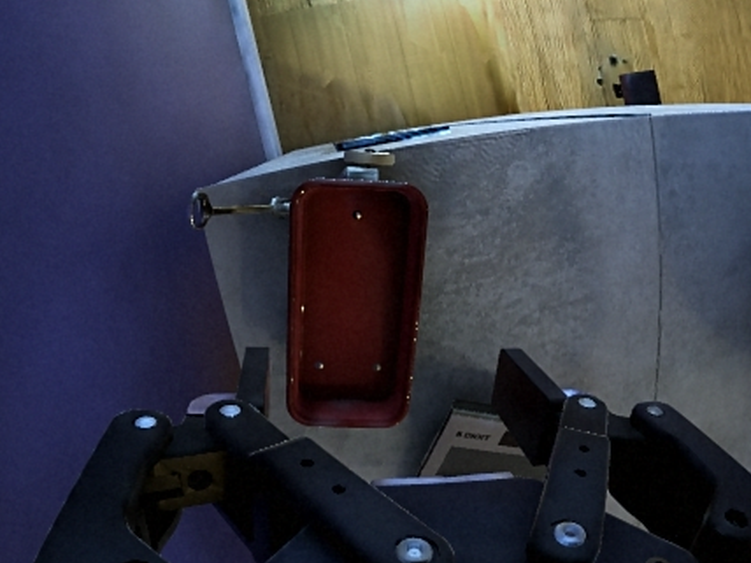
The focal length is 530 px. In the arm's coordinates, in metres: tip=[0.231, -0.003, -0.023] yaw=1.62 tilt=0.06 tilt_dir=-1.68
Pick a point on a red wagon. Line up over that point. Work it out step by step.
Red wagon: pixel (357, 241)
Where the gripper would land: (370, 317)
Error right in the picture ~ -0.007 m
Error up in the picture ~ 0.031 m
Picture right, in the arm's axes = (cos(yaw), sin(yaw)) = (cos(1.62), sin(1.62)) = (-0.049, 0.999)
Picture up, in the arm's axes = (-sin(yaw), cos(yaw)) = (-0.999, -0.049)
Move = error right * picture right + error up * picture up = -0.007 * (-0.049, 0.999) + 0.031 * (-0.999, -0.049) = (-0.031, -0.009) m
New position = tip + move = (0.231, -0.003) + (-0.031, -0.009) = (0.200, -0.012) m
Distance to move = sqrt((-0.031)**2 + (-0.009)**2) = 0.032 m
Lined up before moving (within 0.02 m)? 0.032 >= 0.02, so no
